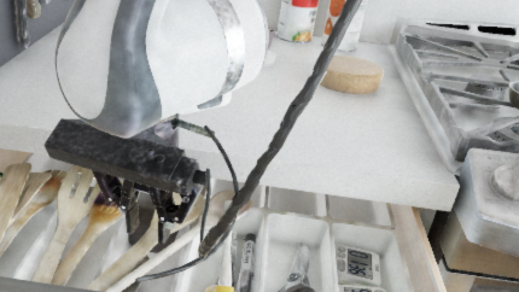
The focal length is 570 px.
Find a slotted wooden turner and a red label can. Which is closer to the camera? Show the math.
Slotted wooden turner: pixel (65, 225), depth ≈ 76.6 cm
Red label can: pixel (297, 15), depth ≈ 114.9 cm
Depths: 76.6 < 114.9
Closer to the camera: slotted wooden turner
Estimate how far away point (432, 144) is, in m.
0.801
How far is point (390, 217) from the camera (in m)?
0.837
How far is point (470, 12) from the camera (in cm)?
119.0
